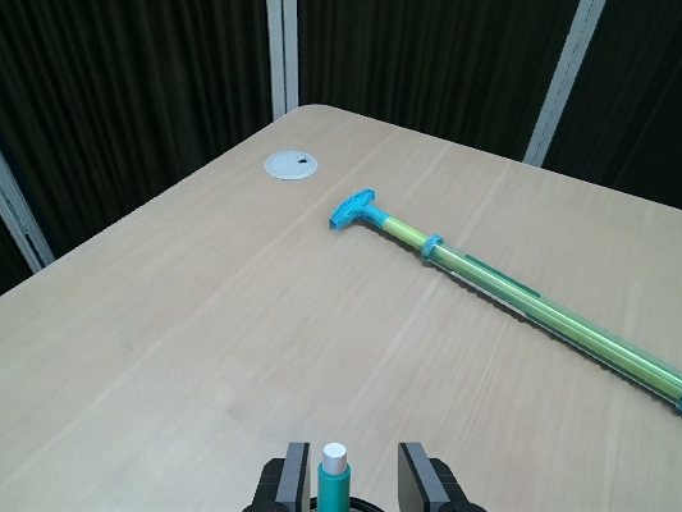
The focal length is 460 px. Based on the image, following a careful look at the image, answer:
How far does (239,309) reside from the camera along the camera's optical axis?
0.45 metres

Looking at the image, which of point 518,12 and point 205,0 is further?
point 518,12

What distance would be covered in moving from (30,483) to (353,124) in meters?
0.61

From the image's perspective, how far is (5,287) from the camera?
0.83 meters

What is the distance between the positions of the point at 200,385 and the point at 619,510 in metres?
0.33

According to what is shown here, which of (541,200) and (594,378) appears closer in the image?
(594,378)

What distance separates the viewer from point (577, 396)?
397 millimetres

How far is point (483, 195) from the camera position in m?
0.61

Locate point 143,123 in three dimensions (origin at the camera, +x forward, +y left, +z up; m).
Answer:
(0.778, 0.340, 0.228)

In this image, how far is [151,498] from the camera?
0.32 metres

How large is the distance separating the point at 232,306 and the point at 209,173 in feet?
0.81

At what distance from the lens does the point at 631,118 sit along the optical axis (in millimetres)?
831

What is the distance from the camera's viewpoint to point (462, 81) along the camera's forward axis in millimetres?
829

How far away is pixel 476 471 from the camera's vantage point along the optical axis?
34.6cm

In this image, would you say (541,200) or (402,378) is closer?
(402,378)

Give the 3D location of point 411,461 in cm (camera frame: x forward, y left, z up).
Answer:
(13.6, -2.1, -6.1)

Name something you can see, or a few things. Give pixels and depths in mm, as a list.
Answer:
- pale blue disc (306, 164): 646 mm

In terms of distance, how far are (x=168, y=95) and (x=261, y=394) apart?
0.59m
